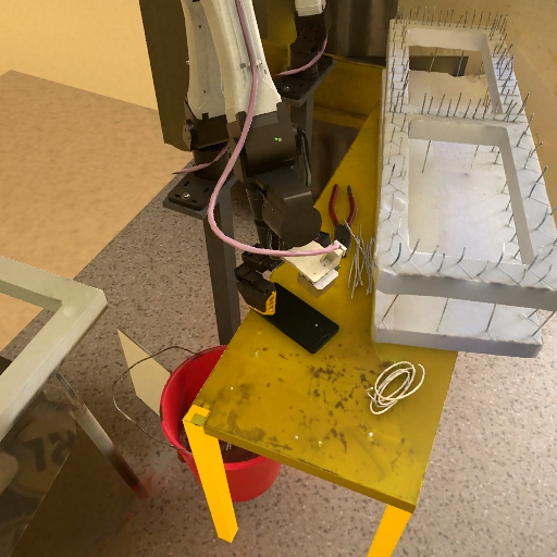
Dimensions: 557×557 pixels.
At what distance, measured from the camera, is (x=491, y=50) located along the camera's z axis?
1184mm

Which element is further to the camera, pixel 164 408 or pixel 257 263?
pixel 164 408

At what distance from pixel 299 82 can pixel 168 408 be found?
0.745 metres

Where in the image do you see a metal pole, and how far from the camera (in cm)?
(115,460), 103.3 cm

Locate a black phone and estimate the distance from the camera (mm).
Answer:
(312, 333), 863 mm

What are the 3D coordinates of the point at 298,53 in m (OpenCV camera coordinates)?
(0.043, -0.480, 1.175)

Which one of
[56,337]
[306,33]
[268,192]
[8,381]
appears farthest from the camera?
[306,33]

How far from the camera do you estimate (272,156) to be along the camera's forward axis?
0.685m

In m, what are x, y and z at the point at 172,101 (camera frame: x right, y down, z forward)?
(-0.370, -0.616, 1.918)

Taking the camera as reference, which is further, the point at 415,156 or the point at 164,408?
the point at 415,156

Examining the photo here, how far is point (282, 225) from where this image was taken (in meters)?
0.657

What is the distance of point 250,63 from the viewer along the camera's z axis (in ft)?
2.105

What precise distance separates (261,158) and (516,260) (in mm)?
507

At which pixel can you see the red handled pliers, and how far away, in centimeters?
[338,236], 100.5 centimeters

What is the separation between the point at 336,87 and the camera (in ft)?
5.124

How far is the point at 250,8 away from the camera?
0.643 metres

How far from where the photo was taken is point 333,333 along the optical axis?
2.830ft

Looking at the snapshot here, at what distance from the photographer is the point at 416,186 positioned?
1.066 meters

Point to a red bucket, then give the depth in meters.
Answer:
(192, 374), 1.151 meters

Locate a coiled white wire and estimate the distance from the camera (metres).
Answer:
[373,398], 0.776 metres

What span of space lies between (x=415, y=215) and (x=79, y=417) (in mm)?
676

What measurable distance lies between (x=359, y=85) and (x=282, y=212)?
1.004 meters
